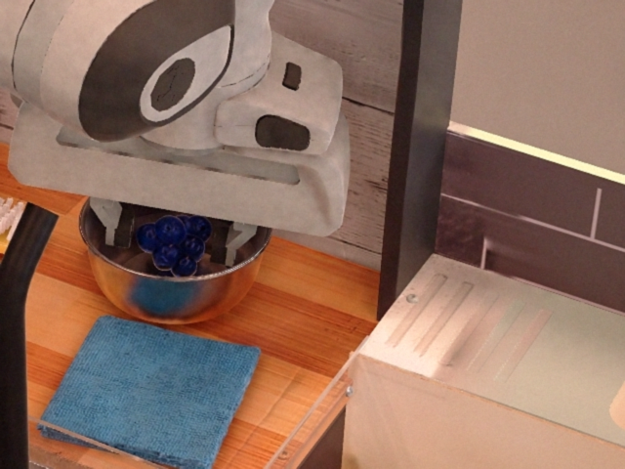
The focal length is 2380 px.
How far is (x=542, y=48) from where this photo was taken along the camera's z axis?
79.01 inches

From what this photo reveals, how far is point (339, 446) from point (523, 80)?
686mm

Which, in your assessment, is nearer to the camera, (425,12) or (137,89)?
(137,89)

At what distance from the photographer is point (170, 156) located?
1383 mm

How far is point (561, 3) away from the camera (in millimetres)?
1975

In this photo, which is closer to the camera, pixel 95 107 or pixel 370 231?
pixel 95 107

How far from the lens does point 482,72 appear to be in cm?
204.8

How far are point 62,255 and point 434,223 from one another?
0.23 m

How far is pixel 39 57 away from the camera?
3.971 feet

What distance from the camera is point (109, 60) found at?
1.20m

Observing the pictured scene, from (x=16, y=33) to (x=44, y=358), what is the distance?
25.1cm

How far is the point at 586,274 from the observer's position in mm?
1421

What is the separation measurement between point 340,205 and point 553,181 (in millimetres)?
126

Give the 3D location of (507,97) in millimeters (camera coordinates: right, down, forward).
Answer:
(168, -118, 2050)

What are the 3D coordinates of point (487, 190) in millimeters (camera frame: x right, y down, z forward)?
(105, -27, 1421)

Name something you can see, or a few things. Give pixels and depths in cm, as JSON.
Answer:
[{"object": "blue toy grapes", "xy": [168, 248], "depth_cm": 144.8}]

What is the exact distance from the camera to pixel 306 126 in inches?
52.44

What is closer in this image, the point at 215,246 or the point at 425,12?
the point at 425,12
